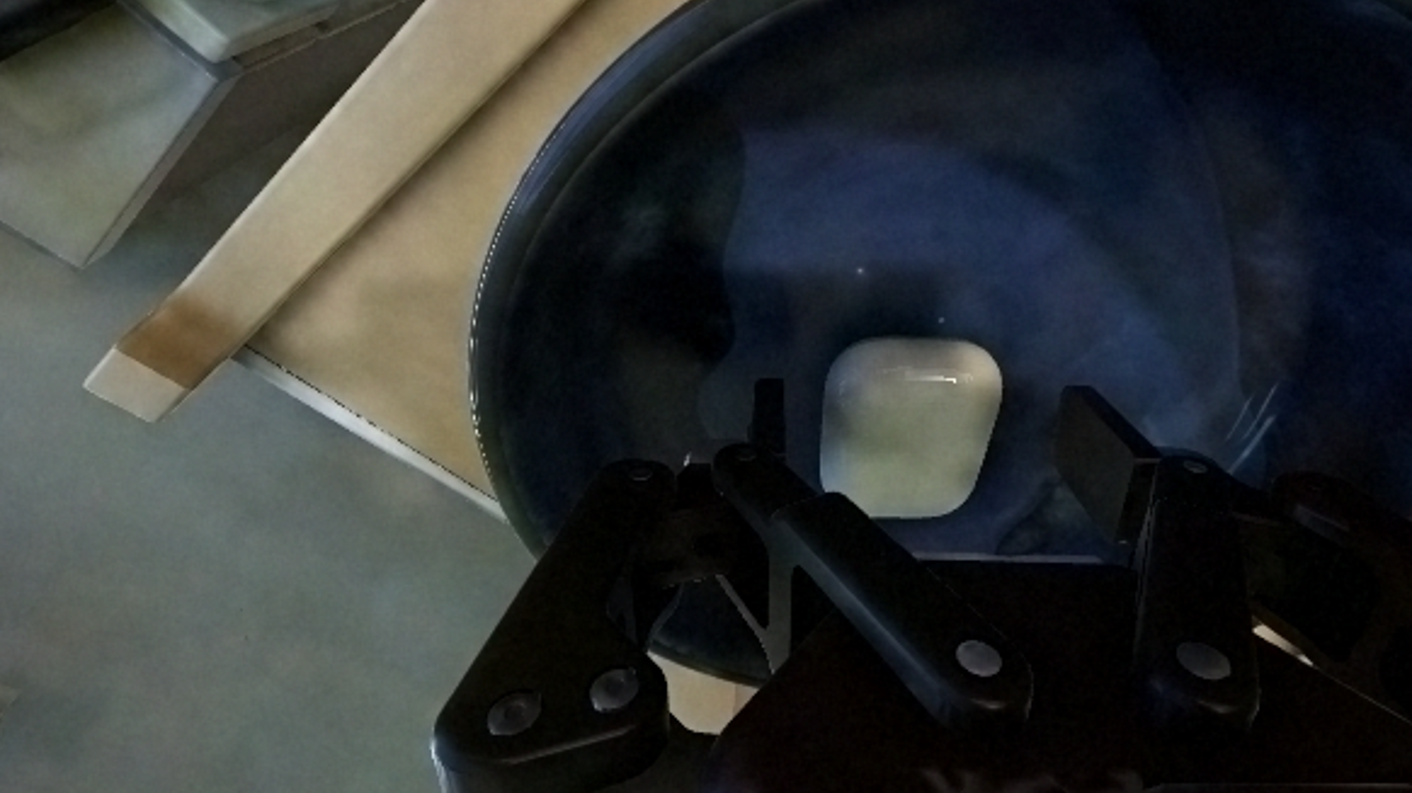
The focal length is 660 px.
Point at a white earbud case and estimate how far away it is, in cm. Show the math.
Position in the image: (932, 435)
Edge pixels: (823, 426), (992, 426)
Span in the image = 992 - 823 = 169 px
Actual span: about 4.2 cm
Depth = focal length * actual span / span in the image = 660 * 4.2 / 169 = 16.4 cm
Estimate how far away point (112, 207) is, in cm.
25.3
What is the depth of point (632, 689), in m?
0.07
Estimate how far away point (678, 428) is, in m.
0.18
